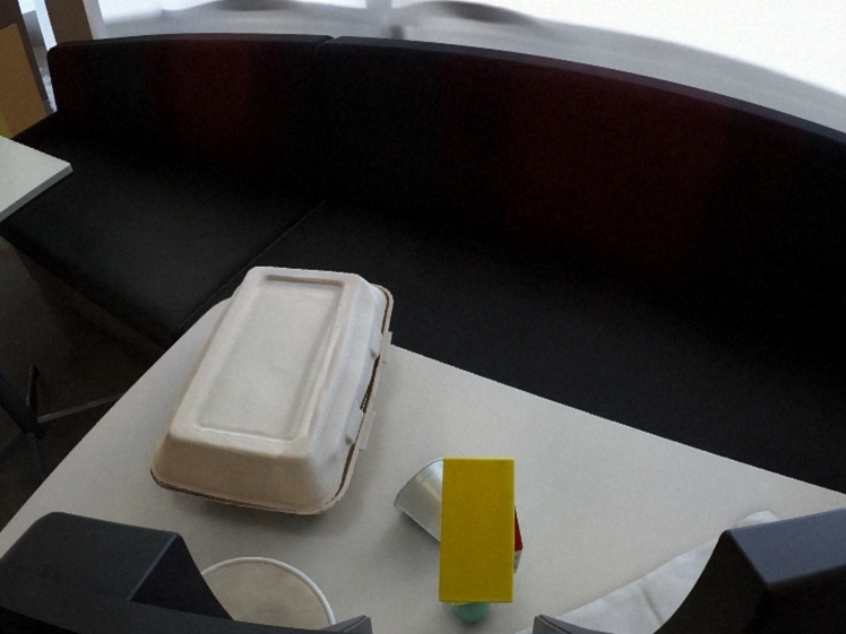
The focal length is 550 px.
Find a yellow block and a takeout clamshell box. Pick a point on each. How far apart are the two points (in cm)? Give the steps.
Yellow block: at (476, 493), depth ≈ 21.1 cm
Takeout clamshell box: at (277, 406), depth ≈ 36.2 cm
Offset across the image ≈ 12.6 cm
Depth offset = 36.2 - 21.1 = 15.1 cm
Total distance = sqrt(offset across the image^2 + depth offset^2) = sqrt(12.6^2 + 15.1^2) = 19.7 cm
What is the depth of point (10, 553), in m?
0.041
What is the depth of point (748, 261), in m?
0.788
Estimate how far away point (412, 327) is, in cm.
87.9
